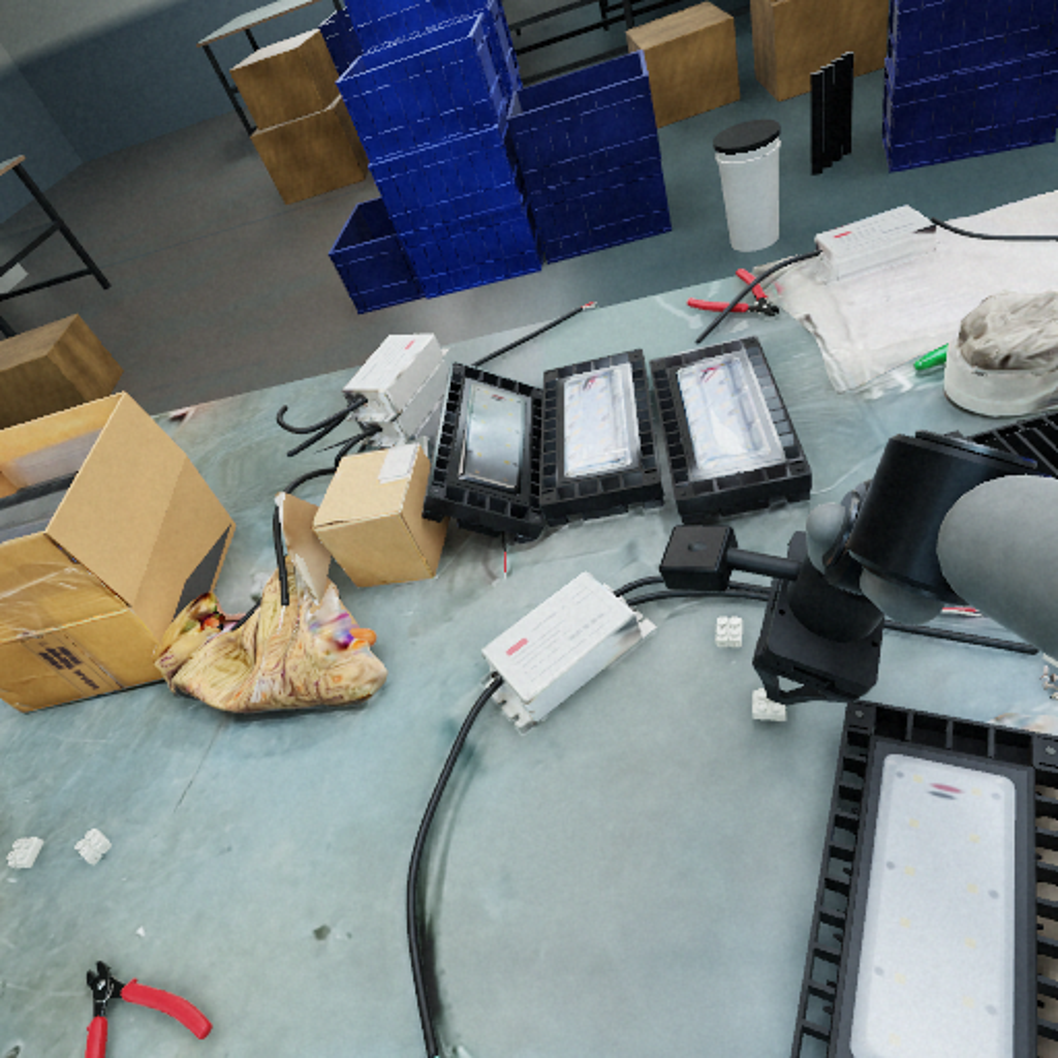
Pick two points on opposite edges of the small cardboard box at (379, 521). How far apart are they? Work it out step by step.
True span: about 15.1 cm
Opposite edges: (368, 450), (389, 584)
Span in the image = sqrt((389 - 368)^2 + (584 - 450)^2) = 136 px
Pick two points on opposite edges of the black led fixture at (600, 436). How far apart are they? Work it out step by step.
True span: about 13.0 cm
Opposite edges: (541, 445), (654, 429)
Span in the image = sqrt((654 - 541)^2 + (445 - 429)^2) = 114 px
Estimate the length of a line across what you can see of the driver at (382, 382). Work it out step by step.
True span: about 20.7 cm
Opposite edges: (307, 433), (439, 345)
Span in the image = sqrt((439 - 307)^2 + (433 - 345)^2) = 159 px
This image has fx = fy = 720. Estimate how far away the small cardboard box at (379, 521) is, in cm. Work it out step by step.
Distance from the camera = focal length * true span / span in the image = 720 * 15.1 / 136 = 79.9 cm
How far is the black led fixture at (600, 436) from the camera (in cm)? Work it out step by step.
Distance from the camera = focal length * true span / span in the image = 720 * 13.0 / 114 = 82.1 cm
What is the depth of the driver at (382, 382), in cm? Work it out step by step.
Distance from the camera = focal length * true span / span in the image = 720 * 20.7 / 159 = 93.7 cm
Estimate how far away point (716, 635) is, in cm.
63.2
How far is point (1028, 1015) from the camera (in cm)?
37.3
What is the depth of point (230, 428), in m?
1.16
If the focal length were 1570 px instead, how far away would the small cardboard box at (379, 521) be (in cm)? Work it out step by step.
Distance from the camera = focal length * true span / span in the image = 1570 * 15.1 / 136 = 174.3 cm
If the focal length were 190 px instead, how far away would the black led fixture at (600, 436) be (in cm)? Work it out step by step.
Distance from the camera = focal length * true span / span in the image = 190 * 13.0 / 114 = 21.7 cm
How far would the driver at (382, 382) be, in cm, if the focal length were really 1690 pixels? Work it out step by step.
Distance from the camera = focal length * true span / span in the image = 1690 * 20.7 / 159 = 220.0 cm
